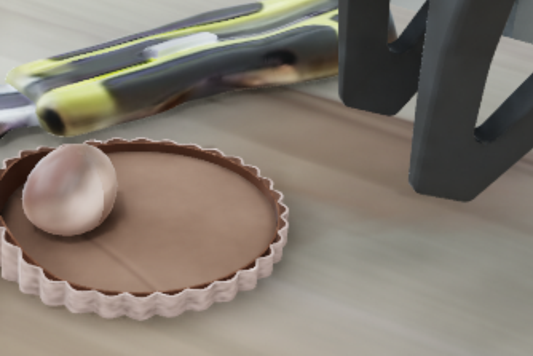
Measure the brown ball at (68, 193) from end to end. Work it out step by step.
Real span ≈ 2.4 cm
Opposite edges: (36, 226), (106, 156)
Apparent span = √((106 − 36)² + (226 − 156)²) = 99 px
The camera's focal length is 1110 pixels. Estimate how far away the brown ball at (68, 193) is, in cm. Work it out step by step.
Distance from the camera = focal length × real span ÷ apparent span = 1110 × 2.4 ÷ 99 = 26.9 cm
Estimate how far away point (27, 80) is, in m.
0.344
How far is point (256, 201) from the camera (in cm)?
31.4
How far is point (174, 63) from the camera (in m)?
0.363
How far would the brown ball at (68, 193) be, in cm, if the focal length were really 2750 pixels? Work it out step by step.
Distance from the camera = focal length × real span ÷ apparent span = 2750 × 2.4 ÷ 99 = 66.7 cm
